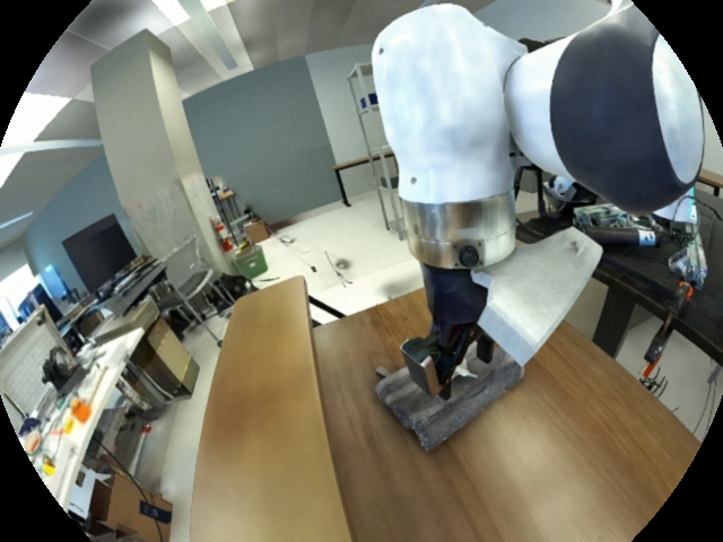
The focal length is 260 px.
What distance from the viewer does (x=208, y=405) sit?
24.6 centimetres

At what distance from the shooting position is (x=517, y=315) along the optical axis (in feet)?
0.378

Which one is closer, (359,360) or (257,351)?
(257,351)

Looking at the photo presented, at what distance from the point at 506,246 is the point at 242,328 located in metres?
0.376

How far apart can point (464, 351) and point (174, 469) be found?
158.8 cm

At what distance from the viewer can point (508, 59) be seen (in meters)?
0.117

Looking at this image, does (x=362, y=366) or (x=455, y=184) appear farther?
(x=362, y=366)

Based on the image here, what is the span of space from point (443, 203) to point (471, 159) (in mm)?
33

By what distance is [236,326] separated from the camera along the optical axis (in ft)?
1.268

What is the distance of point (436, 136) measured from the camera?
131 millimetres

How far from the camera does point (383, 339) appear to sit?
1.534 feet

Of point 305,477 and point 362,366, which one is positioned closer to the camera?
point 305,477

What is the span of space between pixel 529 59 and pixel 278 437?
0.344m

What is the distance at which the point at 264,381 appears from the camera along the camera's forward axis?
0.880 ft

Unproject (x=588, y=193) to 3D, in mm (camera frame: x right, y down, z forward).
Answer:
(605, -207, 498)

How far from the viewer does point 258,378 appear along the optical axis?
0.274 m

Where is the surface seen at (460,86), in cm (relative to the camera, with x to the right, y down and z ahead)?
(5.4, -10.0, 11.2)

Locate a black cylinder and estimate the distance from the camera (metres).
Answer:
(651,239), 0.264 metres
